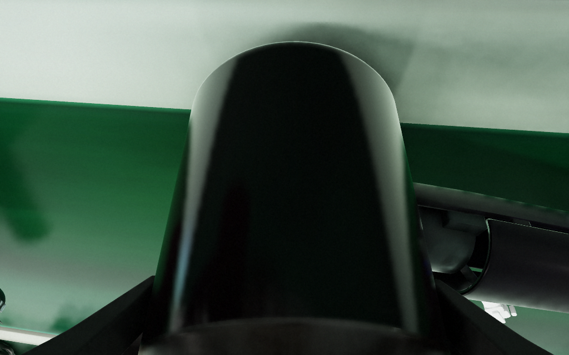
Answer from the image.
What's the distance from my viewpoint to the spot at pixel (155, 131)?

19.3 centimetres

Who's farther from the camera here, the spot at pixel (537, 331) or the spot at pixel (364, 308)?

the spot at pixel (537, 331)

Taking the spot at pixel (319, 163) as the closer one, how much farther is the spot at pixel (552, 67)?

4.2 centimetres

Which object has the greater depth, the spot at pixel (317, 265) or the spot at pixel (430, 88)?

the spot at pixel (430, 88)

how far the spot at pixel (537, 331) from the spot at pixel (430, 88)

25.3 centimetres

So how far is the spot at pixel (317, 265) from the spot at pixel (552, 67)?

11.4 centimetres

